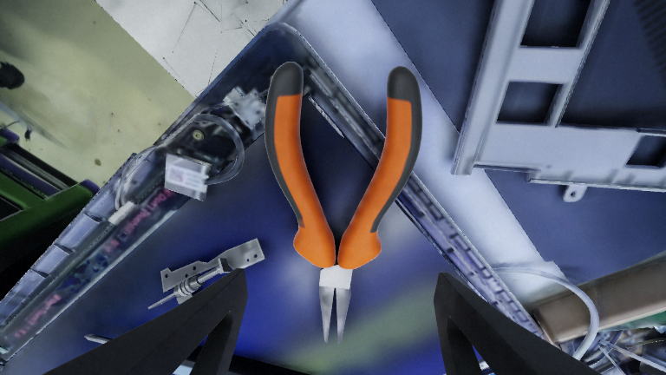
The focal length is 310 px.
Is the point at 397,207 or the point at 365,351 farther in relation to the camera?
the point at 365,351

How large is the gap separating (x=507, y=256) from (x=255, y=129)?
0.547 ft

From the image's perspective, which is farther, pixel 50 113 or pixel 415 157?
pixel 50 113

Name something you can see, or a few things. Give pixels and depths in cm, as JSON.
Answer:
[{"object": "orange needle nose pliers", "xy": [290, 155], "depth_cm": 13.7}, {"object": "grey drive bracket", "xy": [535, 147], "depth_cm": 14.6}, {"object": "silver metal hinge bracket", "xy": [234, 259], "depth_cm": 17.9}]

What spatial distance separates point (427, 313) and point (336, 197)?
0.330ft

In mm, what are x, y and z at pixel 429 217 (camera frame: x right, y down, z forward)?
(52, 16, 166)

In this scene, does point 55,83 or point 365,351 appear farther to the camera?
point 55,83

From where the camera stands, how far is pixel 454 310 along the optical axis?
91 mm

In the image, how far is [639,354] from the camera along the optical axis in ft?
0.69

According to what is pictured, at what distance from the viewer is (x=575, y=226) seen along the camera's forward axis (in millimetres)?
172

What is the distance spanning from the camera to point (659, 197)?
0.529 ft

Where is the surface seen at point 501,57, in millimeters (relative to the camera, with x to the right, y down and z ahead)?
(70, -54, 128)

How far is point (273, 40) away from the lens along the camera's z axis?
13.4cm

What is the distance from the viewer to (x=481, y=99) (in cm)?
13.7

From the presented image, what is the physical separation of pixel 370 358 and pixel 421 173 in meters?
0.14

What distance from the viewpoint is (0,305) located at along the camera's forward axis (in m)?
0.21

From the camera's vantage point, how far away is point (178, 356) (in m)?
0.07

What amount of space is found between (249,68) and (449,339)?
0.437 ft
